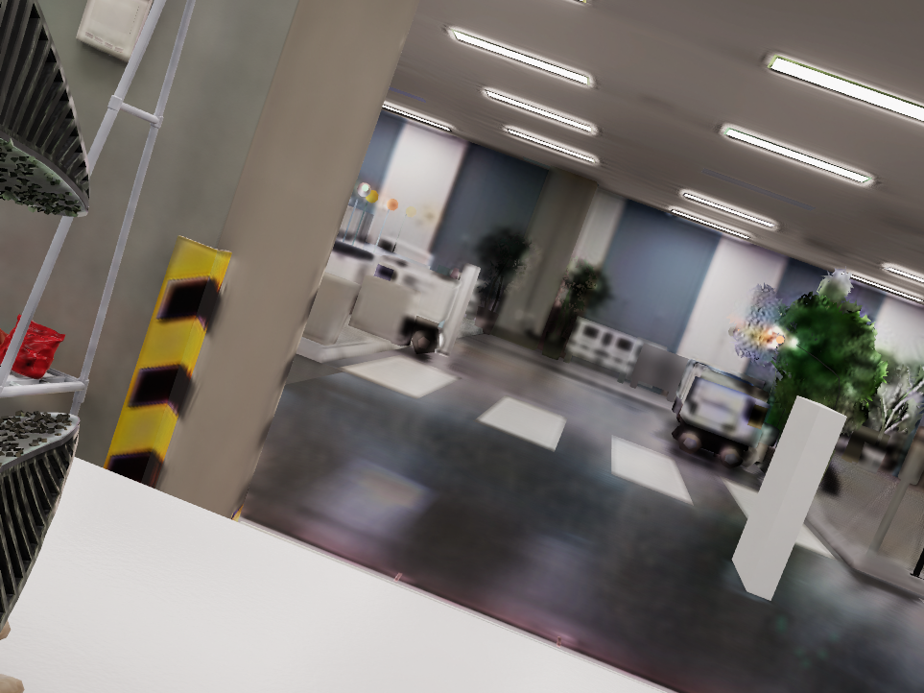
Compute the lateral displacement of the point at (16, 661) from the center of the fingertips. In centimetres, please. A rough figure will do.
Answer:
7 left
Quick check: fingertips to the point at (16, 661), along the approach axis, how far? In centimetres, please. A rough figure will do.
Answer:
12
Range to the point at (201, 591)? In centimetres, please. A rough figure will do.
Answer:
43
